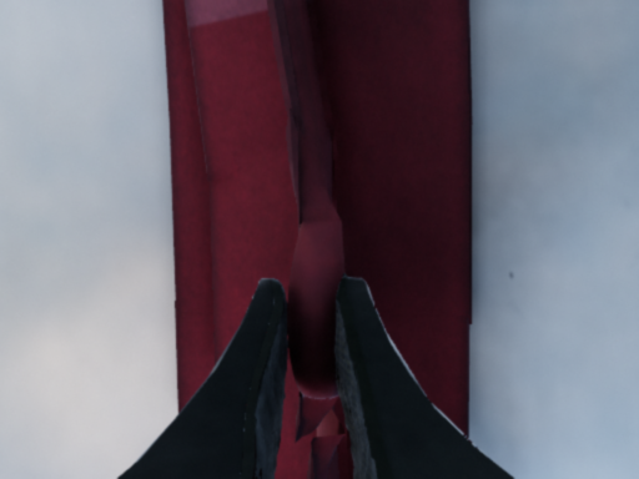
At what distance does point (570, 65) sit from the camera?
219 mm

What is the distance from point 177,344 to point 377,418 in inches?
7.19

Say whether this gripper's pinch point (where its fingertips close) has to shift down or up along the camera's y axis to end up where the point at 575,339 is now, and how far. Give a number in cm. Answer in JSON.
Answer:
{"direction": "down", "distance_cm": 2.6}

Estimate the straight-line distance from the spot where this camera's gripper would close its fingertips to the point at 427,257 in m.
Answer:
0.100

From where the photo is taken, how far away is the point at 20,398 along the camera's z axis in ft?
0.971

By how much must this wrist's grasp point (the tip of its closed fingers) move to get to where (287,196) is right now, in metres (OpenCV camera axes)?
(-0.012, -0.031, 0.085)

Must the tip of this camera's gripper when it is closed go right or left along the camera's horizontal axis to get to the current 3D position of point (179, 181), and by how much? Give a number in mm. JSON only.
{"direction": "left", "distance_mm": 59}

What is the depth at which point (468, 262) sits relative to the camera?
236 mm

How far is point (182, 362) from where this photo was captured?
0.269m

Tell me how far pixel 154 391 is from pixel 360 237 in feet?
0.407

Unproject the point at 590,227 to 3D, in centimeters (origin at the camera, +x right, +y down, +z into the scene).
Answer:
(10.4, -0.5, 22.9)

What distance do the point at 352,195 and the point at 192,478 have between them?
163 millimetres

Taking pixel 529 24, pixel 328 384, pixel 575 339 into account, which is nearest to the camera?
pixel 328 384

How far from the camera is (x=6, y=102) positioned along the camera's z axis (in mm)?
264

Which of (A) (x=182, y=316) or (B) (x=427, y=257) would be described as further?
(A) (x=182, y=316)

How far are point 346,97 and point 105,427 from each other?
0.194 meters

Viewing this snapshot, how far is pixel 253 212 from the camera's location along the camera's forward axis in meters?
0.239

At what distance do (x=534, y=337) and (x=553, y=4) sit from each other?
12.7 cm

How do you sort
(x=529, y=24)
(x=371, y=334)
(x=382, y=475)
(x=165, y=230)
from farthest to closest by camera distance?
(x=165, y=230), (x=529, y=24), (x=371, y=334), (x=382, y=475)

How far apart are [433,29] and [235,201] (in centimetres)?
10.0

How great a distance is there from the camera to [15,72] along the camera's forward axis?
0.854 feet

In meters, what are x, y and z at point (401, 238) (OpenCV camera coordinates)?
(0.032, 0.000, 0.239)

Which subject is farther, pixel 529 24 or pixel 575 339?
pixel 575 339

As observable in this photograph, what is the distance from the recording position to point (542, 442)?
251 mm

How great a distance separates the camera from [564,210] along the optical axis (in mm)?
230

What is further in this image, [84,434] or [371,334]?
[84,434]

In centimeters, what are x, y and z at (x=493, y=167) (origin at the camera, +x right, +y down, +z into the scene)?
(6.7, -2.8, 23.1)
